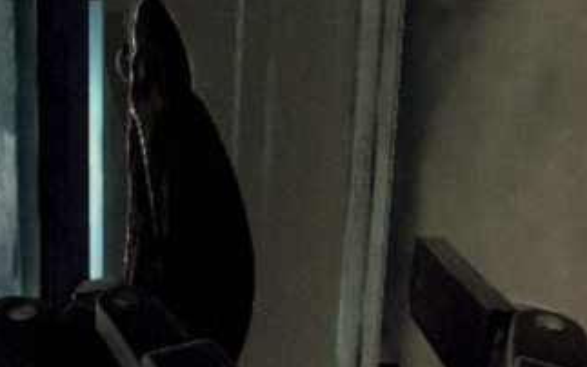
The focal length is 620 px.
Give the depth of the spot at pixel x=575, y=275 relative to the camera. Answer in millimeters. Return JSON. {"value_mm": 245}
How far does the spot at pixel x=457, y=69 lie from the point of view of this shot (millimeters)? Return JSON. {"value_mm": 291}
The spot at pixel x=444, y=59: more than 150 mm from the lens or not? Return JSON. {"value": true}
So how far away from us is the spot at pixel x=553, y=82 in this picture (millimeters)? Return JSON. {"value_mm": 244}
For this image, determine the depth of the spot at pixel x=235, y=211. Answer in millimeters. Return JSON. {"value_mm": 149}
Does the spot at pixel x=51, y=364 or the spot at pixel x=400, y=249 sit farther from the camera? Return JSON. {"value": "spot at pixel x=400, y=249"}
